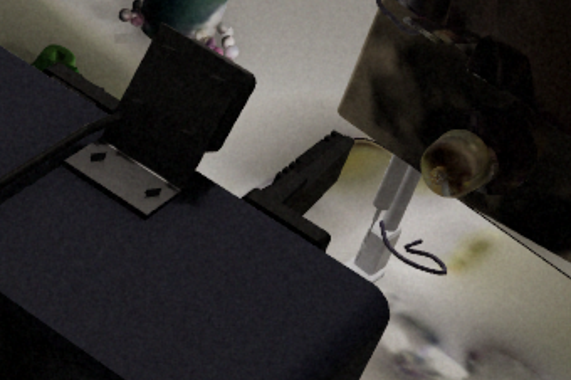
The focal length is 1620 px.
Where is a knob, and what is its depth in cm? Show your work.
Position in the image: (454, 174)
Opposite edges: (423, 179), (486, 147)
Size in pixels = √((486 - 423)² + (179 - 147)²) = 71 px
True size ≈ 2.1 cm
Depth = focal length × true size / size in pixels = 1620 × 2.1 / 71 = 47.9 cm
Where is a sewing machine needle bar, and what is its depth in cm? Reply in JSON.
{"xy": [385, 194], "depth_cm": 61.3}
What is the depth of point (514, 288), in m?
0.672
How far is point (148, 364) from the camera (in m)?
0.372
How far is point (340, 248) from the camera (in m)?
0.669
